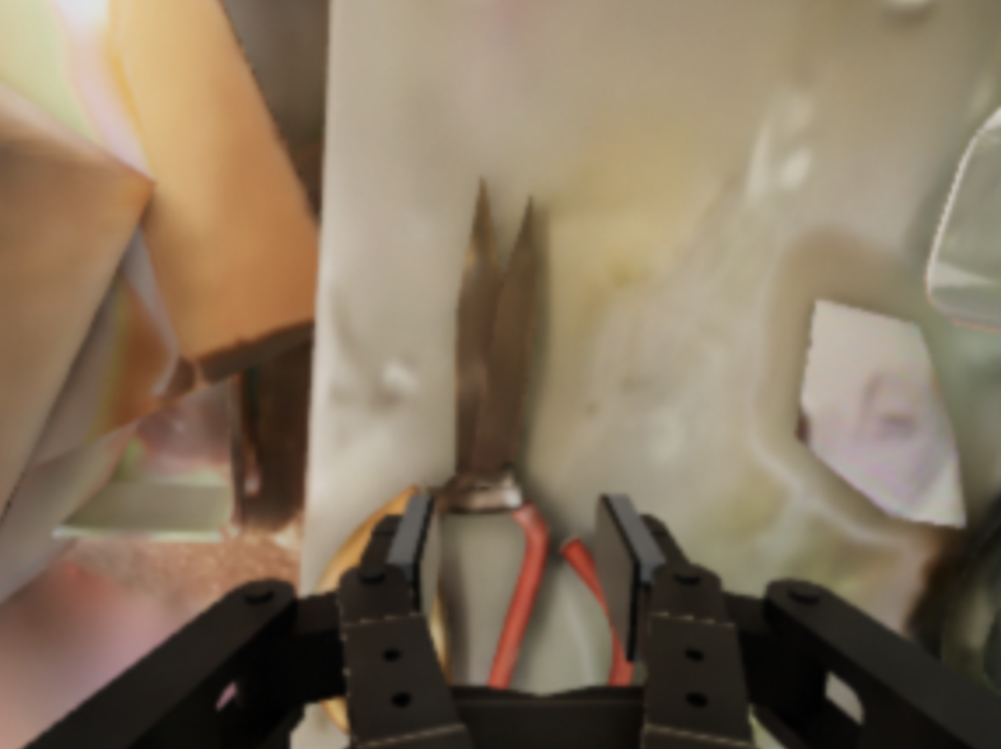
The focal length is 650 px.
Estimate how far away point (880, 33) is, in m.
0.189
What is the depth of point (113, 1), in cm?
50.7
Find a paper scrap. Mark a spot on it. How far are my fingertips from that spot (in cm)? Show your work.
Where the fingertips would meet: pixel (519, 546), depth ≈ 15.8 cm
Paper scrap: pixel (859, 421), depth ≈ 21.4 cm
Forward = object depth − fingertip depth = 21.4 − 15.8 = 5.6 cm
Right of the fingertips ≈ 11.4 cm
Down from the fingertips ≈ -2.8 cm
Distance = √(forward² + right² + down²) = √(5.6² + 11.4² + (-2.8)²) = 13.0 cm
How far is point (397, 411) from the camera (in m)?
0.218
